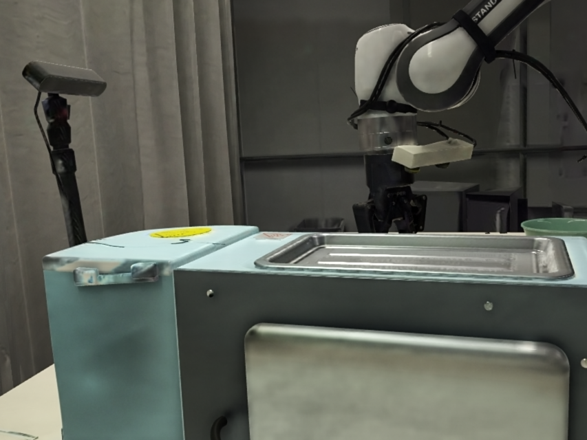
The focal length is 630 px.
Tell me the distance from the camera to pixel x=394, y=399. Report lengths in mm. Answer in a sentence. The distance between the lens and pixel x=394, y=399 is 440 mm.
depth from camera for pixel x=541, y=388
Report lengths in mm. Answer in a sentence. The camera's distance to pixel x=541, y=388 comes out to 404 mm.
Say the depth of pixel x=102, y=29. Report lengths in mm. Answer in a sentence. Measured from the camera, pixel x=102, y=29 is 1401 mm away.
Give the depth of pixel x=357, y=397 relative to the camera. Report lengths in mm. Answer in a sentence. Pixel x=357, y=397 sits 449 mm from the camera.
